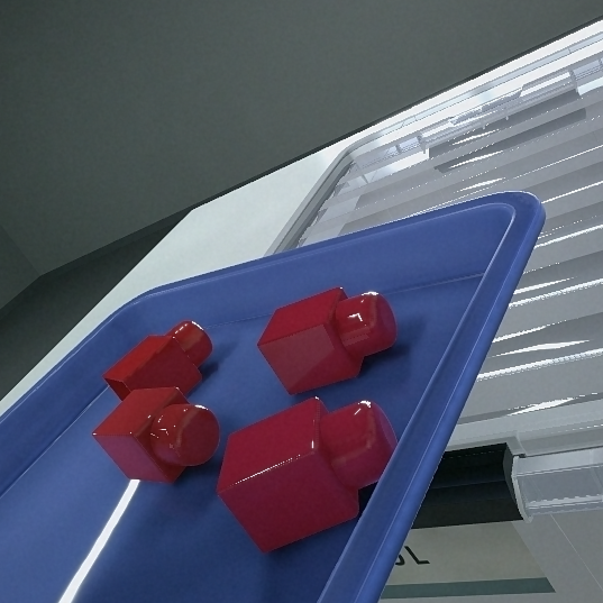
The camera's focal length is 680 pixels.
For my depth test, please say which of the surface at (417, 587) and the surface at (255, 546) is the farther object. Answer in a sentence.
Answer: Comparing the surface at (255, 546) and the surface at (417, 587), the more distant object is the surface at (417, 587).
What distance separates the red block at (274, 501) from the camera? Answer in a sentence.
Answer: The distance between the lens and the red block at (274, 501) is 22.5 centimetres.
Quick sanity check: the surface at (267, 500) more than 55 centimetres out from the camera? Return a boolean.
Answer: false
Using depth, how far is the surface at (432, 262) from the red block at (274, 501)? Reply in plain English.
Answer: Straight-line distance, the surface at (432, 262) to the red block at (274, 501): 16.3 centimetres.
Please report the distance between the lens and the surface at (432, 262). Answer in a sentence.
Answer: From the lens, the surface at (432, 262) is about 34.1 centimetres away.
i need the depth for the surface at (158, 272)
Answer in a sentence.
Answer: The distance between the lens and the surface at (158, 272) is 167.6 centimetres.
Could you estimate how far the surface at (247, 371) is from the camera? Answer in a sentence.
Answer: The surface at (247, 371) has a depth from the camera of 37.2 centimetres.
